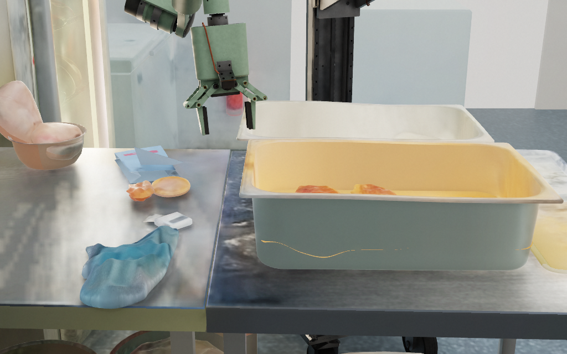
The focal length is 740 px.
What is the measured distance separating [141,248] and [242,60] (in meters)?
0.378

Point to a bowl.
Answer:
[29,152]

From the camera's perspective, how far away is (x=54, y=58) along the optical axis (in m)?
2.116

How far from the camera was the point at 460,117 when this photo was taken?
1748 millimetres

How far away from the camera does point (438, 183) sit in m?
1.511

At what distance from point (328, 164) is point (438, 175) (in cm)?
22.6

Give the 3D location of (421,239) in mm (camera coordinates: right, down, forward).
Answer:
(232, 105, 1241)

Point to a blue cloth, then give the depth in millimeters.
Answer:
(123, 275), 1179 millimeters

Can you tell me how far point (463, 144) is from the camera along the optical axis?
148.9 centimetres

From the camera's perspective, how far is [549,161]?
5.959ft

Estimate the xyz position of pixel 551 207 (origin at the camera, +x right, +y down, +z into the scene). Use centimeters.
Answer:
(55.5, 6.4, 153.0)

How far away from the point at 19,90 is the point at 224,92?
0.688 metres

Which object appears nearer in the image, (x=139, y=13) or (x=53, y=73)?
(x=139, y=13)

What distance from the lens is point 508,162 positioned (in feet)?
4.721

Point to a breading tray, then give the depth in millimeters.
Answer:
[434,229], 1234 millimeters

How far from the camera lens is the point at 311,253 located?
1.255 metres

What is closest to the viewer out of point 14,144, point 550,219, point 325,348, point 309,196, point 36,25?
point 309,196

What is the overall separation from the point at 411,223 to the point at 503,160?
33.7cm

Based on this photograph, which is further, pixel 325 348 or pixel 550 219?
pixel 325 348

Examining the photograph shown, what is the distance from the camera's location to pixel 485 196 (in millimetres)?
1487
